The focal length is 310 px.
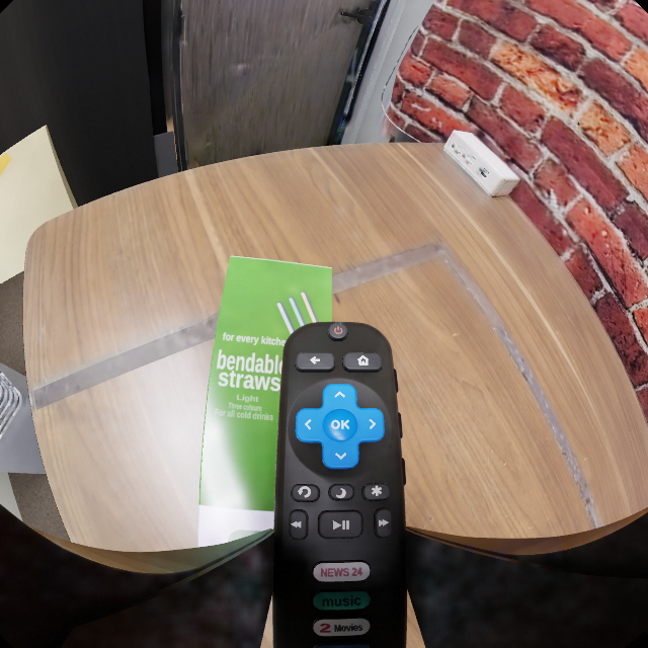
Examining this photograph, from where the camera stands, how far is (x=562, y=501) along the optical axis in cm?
23.5

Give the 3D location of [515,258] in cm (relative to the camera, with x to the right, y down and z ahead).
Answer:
(28.1, -9.6, 38.7)

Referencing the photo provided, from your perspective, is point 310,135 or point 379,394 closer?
point 379,394

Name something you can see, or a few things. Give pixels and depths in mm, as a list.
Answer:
- white box (478,152): 430 mm
- black handheld gadget (350,593): 65 mm

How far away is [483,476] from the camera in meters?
0.23

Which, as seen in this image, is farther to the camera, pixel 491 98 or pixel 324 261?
pixel 491 98

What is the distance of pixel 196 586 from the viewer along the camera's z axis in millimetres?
29

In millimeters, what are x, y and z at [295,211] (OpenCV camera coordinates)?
(-32, -124, 325)

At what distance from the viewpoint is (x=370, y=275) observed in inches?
12.02

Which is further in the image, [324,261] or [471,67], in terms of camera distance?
[471,67]

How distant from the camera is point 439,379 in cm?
27.0

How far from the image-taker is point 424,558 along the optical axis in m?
0.06

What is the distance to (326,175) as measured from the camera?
36.6 cm

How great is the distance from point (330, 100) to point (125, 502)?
1.89 m

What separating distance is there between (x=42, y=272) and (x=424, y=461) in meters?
0.41

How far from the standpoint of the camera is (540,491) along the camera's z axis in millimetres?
237

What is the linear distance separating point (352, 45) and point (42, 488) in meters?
2.42

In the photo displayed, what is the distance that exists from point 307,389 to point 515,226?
1.630ft
